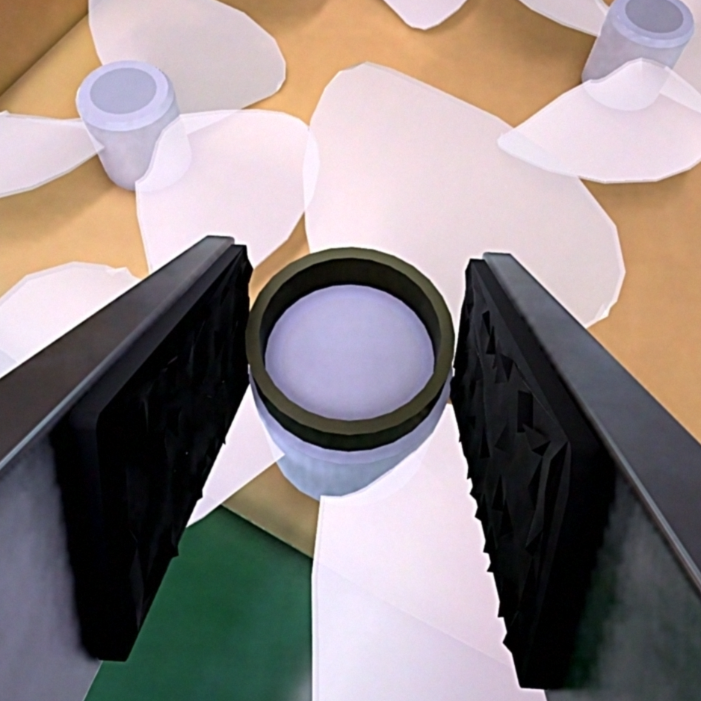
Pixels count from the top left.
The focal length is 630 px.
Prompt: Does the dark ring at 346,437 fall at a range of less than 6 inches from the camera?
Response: Yes.

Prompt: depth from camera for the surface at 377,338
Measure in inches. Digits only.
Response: 3.7

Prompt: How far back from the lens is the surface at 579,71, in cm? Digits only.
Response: 25.4

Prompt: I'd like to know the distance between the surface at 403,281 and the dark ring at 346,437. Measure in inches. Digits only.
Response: 1.0

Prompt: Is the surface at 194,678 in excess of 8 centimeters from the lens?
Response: Yes.

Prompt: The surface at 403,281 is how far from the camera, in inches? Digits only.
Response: 3.6

